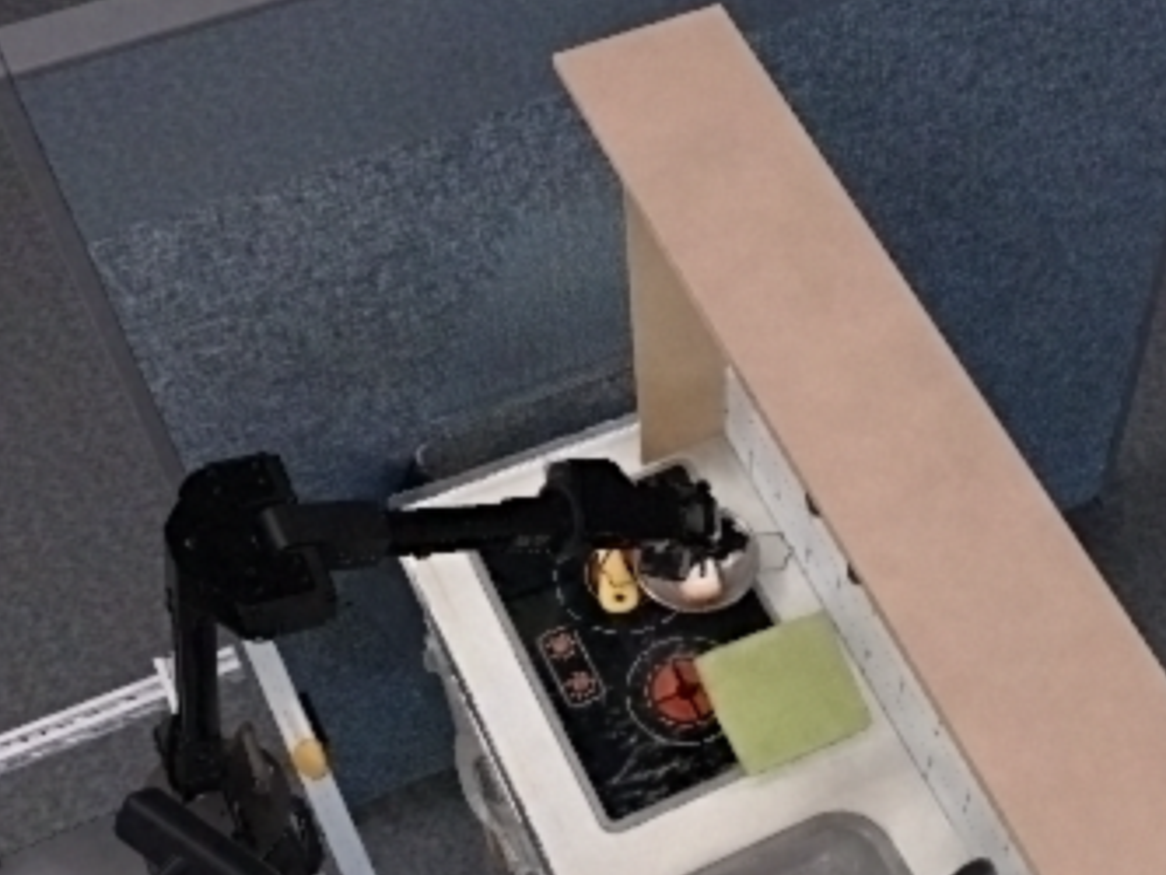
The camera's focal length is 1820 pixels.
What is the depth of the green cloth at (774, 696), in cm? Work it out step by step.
True span ~ 10.8 cm
Endpoints: (718, 720), (847, 666)
Apparent span = sqrt((847 - 718)**2 + (720 - 666)**2) = 140 px
Distance from the camera = focal length * true span / apparent span = 1820 * 10.8 / 140 = 140.4 cm
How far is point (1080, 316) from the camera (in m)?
1.97
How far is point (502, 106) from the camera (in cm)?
136.9
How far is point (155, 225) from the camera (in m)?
1.30
